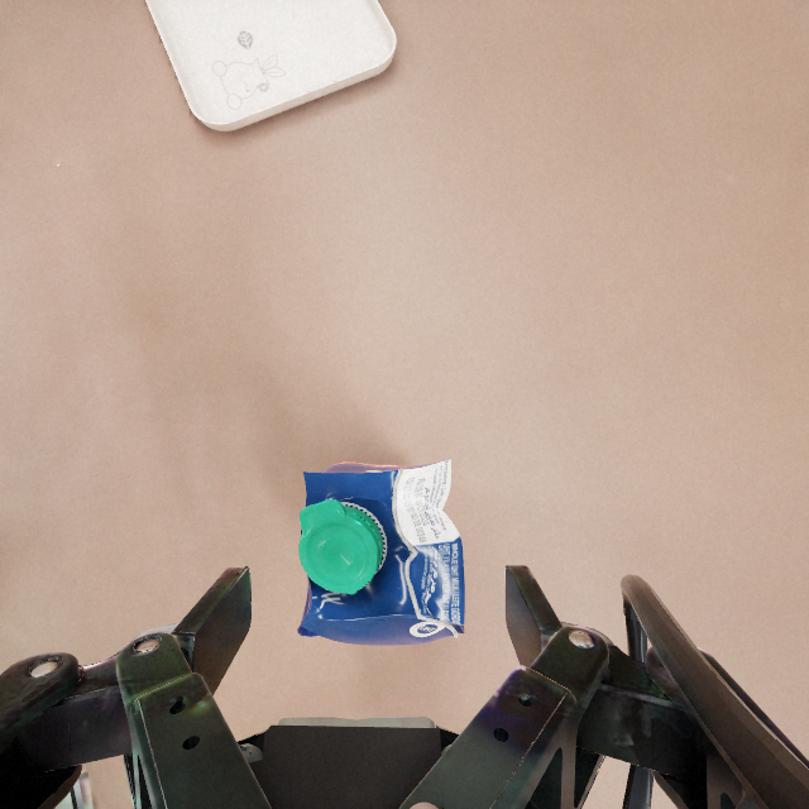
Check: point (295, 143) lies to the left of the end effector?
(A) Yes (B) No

A

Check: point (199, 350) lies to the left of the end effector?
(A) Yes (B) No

A

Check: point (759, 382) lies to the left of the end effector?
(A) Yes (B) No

B

